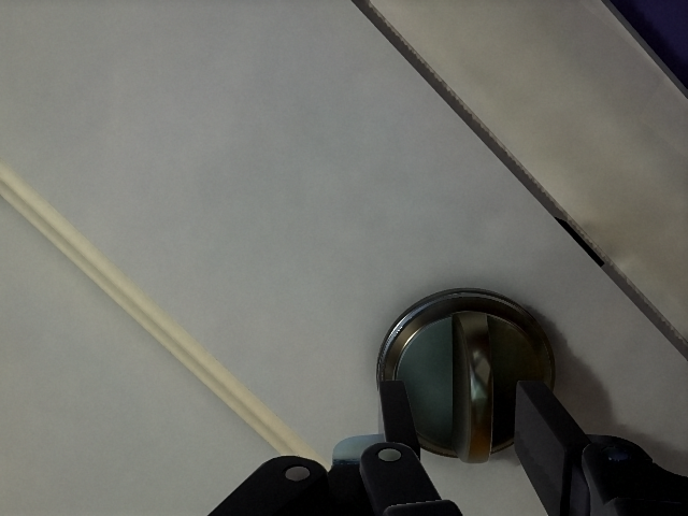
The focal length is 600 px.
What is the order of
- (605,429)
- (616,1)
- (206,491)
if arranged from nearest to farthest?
(616,1) → (605,429) → (206,491)

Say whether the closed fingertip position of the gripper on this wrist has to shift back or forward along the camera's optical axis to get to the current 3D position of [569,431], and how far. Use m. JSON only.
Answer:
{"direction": "back", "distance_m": 0.032}

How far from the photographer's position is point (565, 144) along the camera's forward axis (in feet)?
0.642

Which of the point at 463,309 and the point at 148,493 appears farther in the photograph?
the point at 148,493

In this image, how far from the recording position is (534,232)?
20.8cm

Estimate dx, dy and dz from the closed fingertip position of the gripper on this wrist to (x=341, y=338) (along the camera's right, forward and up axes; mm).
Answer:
(-33, 50, 14)

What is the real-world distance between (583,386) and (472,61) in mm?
121

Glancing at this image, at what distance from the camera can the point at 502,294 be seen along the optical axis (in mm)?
212

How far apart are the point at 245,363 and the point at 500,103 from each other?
12.7cm

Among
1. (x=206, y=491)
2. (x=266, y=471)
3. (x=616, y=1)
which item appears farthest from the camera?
(x=206, y=491)

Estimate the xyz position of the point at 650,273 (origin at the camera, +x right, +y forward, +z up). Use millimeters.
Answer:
(105, 206, -5)

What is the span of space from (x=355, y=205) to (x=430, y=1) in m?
0.069

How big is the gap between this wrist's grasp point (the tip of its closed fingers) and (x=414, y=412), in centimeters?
4.4

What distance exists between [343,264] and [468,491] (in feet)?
0.326

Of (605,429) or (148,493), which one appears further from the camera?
(148,493)

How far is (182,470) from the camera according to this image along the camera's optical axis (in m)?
0.241

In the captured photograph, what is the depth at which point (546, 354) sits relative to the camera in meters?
0.207

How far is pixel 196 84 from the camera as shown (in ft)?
0.660

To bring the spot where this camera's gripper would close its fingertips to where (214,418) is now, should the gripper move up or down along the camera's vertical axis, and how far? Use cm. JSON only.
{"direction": "down", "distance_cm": 2.0}

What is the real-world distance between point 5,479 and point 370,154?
0.646 ft

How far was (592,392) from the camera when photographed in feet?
0.717

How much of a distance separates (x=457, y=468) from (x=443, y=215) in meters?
0.096

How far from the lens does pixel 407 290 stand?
0.699ft

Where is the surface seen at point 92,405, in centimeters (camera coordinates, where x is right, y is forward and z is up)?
(-9.9, 23.7, -5.8)

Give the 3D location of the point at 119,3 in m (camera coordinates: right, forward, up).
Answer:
(-0.073, 0.197, 0.083)

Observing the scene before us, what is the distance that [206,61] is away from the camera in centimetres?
20.0

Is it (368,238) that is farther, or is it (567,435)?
(368,238)
